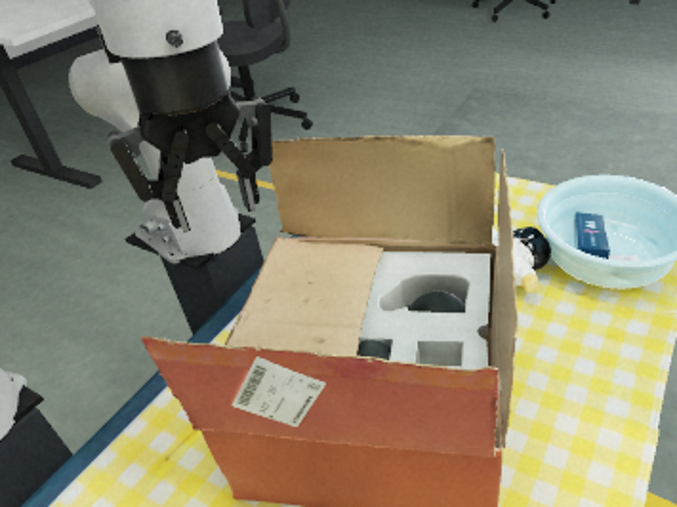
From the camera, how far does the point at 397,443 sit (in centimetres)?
56.0

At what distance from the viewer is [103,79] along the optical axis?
93.5cm

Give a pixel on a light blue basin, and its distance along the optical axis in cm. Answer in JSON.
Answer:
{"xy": [632, 231], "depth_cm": 102.5}

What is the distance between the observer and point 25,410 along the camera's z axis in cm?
89.7

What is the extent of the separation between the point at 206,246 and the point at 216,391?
0.61 metres

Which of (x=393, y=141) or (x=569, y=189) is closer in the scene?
(x=393, y=141)

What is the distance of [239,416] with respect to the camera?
58.1 centimetres

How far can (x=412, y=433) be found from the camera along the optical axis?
538 mm

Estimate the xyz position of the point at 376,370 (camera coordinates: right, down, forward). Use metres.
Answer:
(0.032, 0.097, 0.471)

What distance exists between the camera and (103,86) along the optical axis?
938mm

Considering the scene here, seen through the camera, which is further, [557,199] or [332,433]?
[557,199]

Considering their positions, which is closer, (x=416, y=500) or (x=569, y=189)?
(x=416, y=500)

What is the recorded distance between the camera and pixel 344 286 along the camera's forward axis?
765 millimetres

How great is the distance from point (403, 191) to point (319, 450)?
357 millimetres

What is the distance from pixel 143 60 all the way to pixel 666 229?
0.91m

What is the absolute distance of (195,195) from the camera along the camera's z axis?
1.07 m

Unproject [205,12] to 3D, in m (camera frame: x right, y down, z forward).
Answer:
(-0.098, -0.178, 0.430)

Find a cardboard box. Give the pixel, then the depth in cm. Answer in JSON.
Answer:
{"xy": [307, 376], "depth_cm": 49.9}

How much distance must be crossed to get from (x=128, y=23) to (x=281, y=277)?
0.43m
